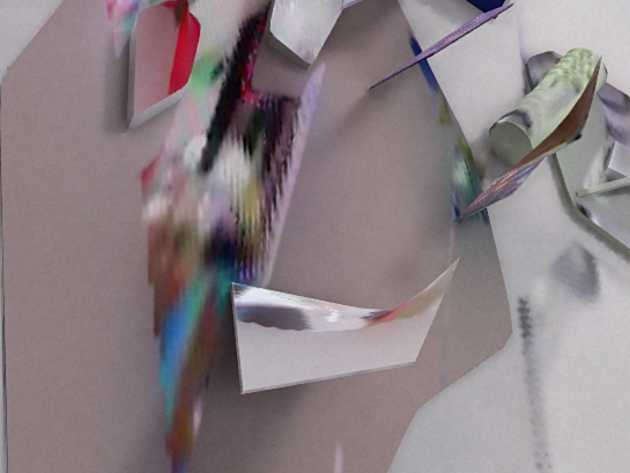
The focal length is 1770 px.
Query: i need the depth for the small container @ (154,81)
(1) 5.5 feet (2) 0.7 feet (3) 2.8 feet (4) 1.4 feet
Result: (1) 5.5 feet
Query: i need the depth for pixel (128,456)
(1) 11.1 feet (2) 3.3 feet (3) 4.9 feet (4) 7.4 feet
Result: (3) 4.9 feet
Query: i need the depth for the white container @ (297,345)
(1) 14.9 feet (2) 4.9 feet (3) 25.9 feet (4) 8.5 feet
Result: (2) 4.9 feet
Query: i need the depth for the thin purple sheet @ (454,36)
(1) 8.8 feet (2) 5.7 feet (3) 2.3 feet (4) 3.6 feet
Result: (2) 5.7 feet
